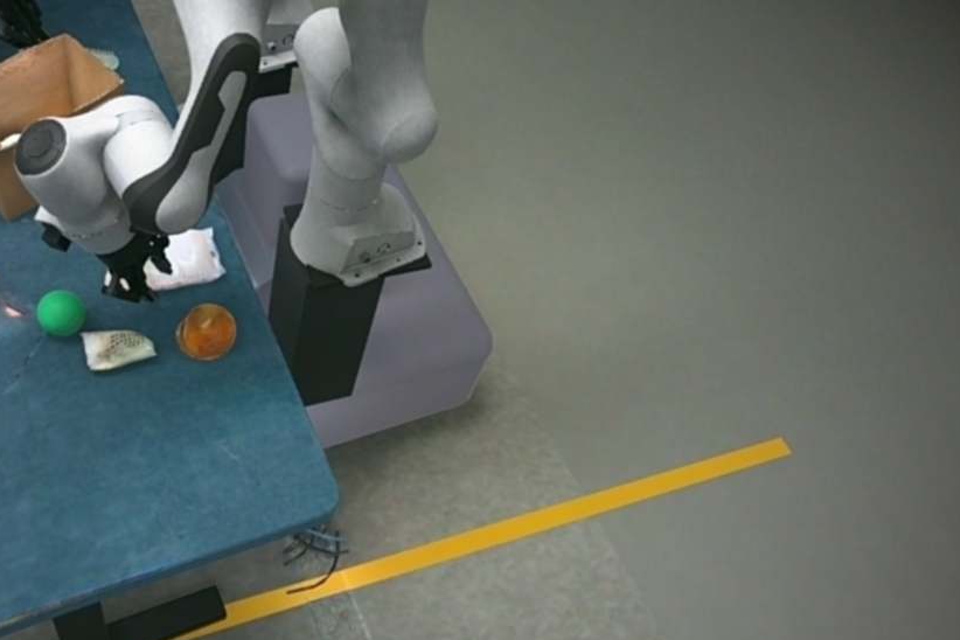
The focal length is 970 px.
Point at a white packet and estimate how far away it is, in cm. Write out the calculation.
Location: (98, 347)
Edge pixels: (86, 352), (152, 344)
Apparent size = √((152 - 86)² + (352 - 344)²) = 66 px
Real size ≈ 9.3 cm
Depth = focal length · real size / apparent size = 970 · 9.3 / 66 = 136.7 cm
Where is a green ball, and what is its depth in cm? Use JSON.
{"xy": [61, 318], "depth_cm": 135.7}
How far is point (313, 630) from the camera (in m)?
2.01
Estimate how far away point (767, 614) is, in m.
2.25
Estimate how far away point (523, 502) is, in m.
2.27
